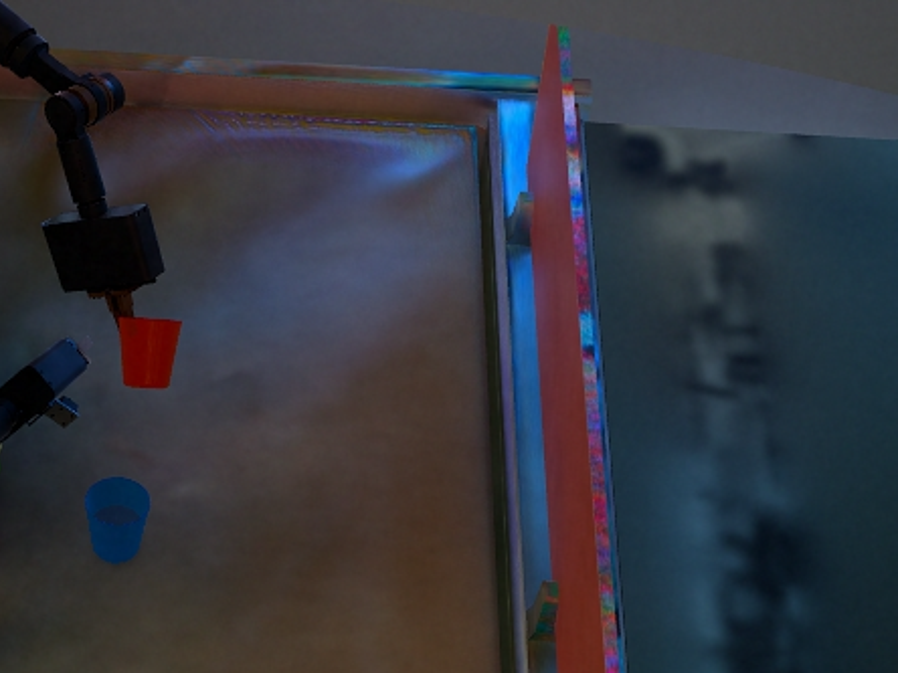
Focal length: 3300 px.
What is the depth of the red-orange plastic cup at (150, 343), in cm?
407.6
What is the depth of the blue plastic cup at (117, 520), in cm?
398.3
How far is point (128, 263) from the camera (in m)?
4.026
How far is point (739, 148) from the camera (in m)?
4.622
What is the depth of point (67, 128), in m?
4.012
